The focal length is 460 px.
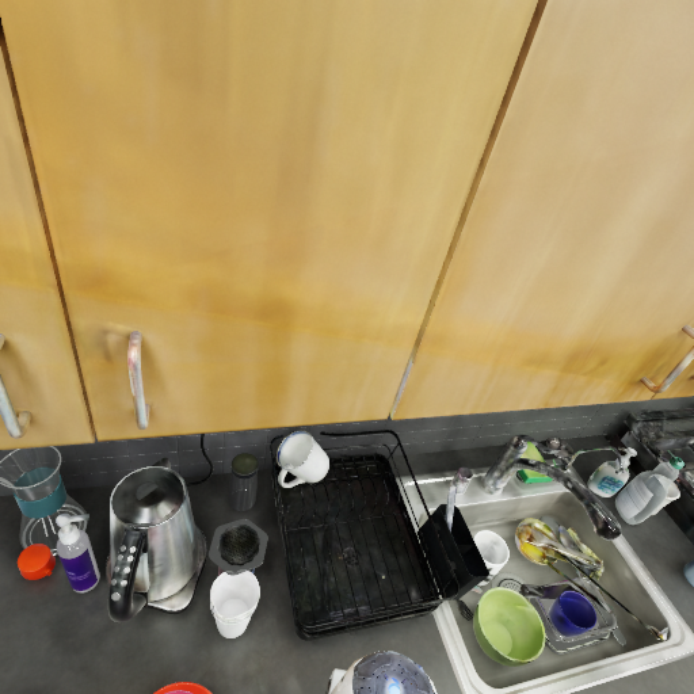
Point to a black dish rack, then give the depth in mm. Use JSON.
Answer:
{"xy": [365, 534], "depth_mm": 995}

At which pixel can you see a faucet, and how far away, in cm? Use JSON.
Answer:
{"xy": [494, 477], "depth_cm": 114.3}

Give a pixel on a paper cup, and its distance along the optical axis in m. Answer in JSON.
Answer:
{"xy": [237, 593], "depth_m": 0.837}

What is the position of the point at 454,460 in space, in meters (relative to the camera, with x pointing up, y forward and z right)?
(-0.302, 1.235, 0.288)

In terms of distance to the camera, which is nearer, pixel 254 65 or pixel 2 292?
pixel 254 65

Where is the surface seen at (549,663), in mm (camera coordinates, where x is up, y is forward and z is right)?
(-694, 1014, 444)

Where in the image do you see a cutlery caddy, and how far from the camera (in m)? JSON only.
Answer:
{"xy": [465, 544], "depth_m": 0.925}

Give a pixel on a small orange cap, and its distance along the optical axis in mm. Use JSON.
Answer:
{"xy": [35, 567], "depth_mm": 820}

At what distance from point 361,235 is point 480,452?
100.7cm

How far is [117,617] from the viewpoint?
68.9 centimetres

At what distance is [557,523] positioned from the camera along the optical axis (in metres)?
1.264

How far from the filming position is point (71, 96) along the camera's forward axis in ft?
0.973

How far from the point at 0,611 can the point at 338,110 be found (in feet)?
3.166

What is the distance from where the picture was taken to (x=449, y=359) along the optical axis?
0.556m

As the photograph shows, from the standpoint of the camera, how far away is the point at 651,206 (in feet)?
1.571

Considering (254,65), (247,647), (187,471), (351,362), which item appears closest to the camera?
(254,65)

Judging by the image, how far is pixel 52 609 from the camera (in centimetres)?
80.5

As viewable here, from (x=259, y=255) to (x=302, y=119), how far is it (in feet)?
0.381

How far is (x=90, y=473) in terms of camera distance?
0.962 m

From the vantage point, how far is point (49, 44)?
0.277m

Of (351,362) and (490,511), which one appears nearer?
(351,362)

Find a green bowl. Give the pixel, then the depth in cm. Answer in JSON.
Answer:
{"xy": [515, 641], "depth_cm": 102.3}

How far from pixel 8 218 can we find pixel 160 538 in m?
0.567
